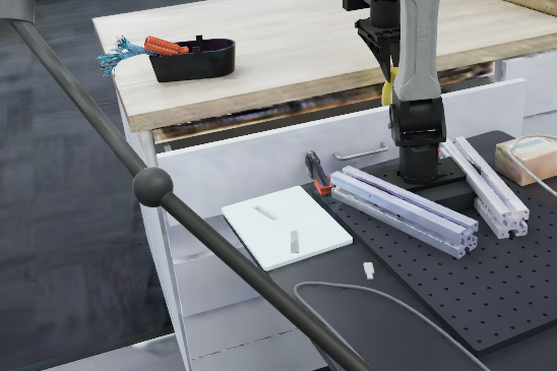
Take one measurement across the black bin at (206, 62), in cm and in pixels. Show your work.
True span ≈ 17.2 cm
Edge pixels: (150, 61), (235, 53)
Span in the image = √((235 - 150)² + (61 - 53)²) = 85 px
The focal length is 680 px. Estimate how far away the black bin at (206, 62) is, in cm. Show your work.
Distance from the camera = focal length × true span / span in the image = 680 × 17.2 / 85 = 137.6 cm
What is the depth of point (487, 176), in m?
1.089
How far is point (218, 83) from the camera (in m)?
1.353
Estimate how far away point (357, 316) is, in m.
0.896
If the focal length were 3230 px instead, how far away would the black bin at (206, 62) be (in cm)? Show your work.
Distance from the camera = focal length × true span / span in the image = 3230 × 17.2 / 85 = 653.6 cm
